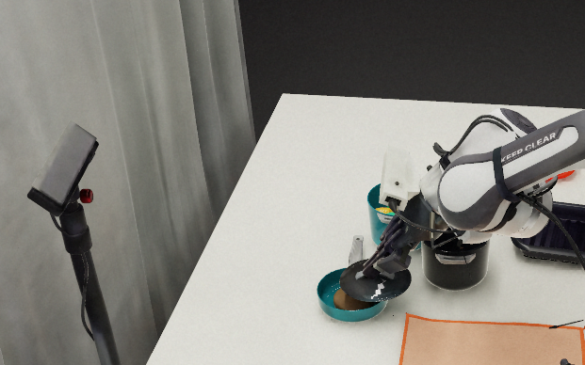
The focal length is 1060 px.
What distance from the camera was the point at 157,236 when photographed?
193.5 centimetres

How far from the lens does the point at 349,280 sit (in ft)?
5.395

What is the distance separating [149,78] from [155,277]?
0.368 m

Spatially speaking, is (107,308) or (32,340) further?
(107,308)

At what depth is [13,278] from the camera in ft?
4.796

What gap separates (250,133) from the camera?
2.496 meters

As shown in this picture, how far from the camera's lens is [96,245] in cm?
165.8

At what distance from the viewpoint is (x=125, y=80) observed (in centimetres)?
176.2

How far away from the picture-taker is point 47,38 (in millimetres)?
1463

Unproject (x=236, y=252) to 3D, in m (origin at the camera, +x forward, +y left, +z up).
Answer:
(1.836, 0.095, -0.121)

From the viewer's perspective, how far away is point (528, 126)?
1.449 m

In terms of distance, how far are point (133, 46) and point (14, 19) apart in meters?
0.392

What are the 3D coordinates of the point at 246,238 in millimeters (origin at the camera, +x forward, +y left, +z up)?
(1869, 80, -99)

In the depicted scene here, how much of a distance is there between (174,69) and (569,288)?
803 mm

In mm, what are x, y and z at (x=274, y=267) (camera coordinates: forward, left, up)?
(1790, 30, -144)

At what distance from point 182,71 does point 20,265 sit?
610 millimetres

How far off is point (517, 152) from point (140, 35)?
0.733 meters

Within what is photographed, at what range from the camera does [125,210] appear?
1.757 metres

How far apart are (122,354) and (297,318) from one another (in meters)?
0.313
